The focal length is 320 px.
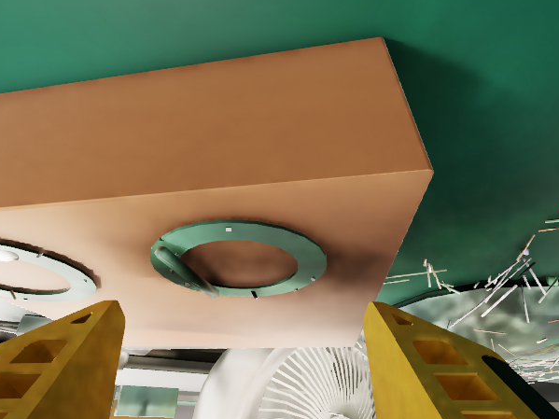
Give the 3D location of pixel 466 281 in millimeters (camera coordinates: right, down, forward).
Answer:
(177, 69, 319)

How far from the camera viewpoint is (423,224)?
229 millimetres

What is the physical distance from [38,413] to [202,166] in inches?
2.74

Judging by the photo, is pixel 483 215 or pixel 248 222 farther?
pixel 483 215

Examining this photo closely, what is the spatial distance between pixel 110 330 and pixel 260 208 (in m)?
0.07

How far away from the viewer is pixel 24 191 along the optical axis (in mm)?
94

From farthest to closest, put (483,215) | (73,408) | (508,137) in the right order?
(483,215), (508,137), (73,408)

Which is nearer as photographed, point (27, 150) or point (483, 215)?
point (27, 150)

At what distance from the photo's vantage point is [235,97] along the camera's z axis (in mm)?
108

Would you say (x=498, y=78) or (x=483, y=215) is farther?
(x=483, y=215)

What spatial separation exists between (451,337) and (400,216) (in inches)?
1.45

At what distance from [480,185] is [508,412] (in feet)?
0.49

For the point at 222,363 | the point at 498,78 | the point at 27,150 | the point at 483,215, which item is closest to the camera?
the point at 27,150

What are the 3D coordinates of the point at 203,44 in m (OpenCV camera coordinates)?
(-0.028, -0.061, 0.117)

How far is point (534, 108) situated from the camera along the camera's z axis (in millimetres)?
149

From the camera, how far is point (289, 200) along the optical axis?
0.09 m

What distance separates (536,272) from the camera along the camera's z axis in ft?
0.99

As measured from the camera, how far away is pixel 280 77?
0.11 meters

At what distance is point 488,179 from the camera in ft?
0.62

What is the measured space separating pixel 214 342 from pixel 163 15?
0.23 m

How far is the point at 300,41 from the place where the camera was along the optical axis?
0.12 metres

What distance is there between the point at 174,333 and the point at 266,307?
9.3 cm

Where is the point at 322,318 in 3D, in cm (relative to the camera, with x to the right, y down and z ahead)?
(2.5, 6.6, 19.3)
